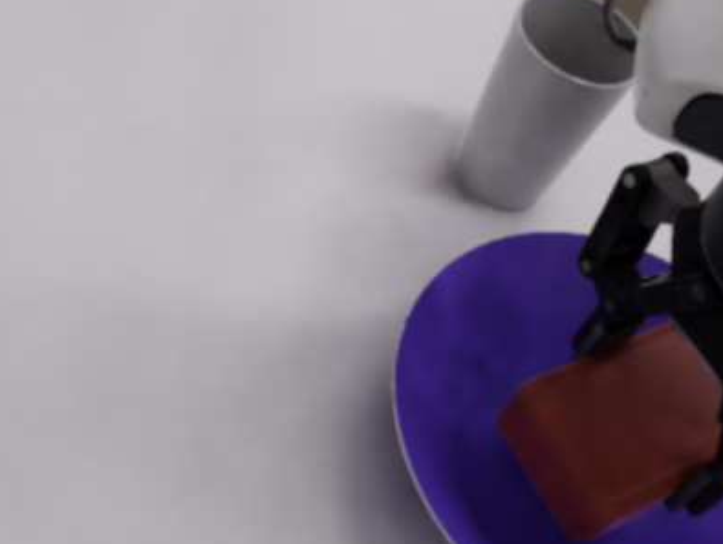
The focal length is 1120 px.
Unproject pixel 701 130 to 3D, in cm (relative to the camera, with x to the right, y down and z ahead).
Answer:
(9.3, -3.9, 31.6)

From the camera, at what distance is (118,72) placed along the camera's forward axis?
0.573 meters

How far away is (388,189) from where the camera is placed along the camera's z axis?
582 millimetres

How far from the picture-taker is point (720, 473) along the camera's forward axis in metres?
0.430

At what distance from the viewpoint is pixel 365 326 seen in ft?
1.725

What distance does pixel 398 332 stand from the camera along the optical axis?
0.530 metres

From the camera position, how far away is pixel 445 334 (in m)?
0.495

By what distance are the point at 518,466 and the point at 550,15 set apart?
222 millimetres

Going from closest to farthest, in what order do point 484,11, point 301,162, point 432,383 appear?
point 432,383, point 301,162, point 484,11

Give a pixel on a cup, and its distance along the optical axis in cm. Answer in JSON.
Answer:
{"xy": [498, 154], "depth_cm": 56.6}

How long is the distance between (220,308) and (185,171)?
8.1 cm

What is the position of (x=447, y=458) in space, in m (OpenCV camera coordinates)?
(0.037, 0.080, 0.481)

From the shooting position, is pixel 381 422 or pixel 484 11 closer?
pixel 381 422

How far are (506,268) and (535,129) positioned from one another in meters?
0.074

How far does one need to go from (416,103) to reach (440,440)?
0.220 m

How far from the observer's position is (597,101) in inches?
20.70

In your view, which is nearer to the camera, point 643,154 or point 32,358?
point 32,358

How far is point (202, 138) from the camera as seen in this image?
0.564 metres
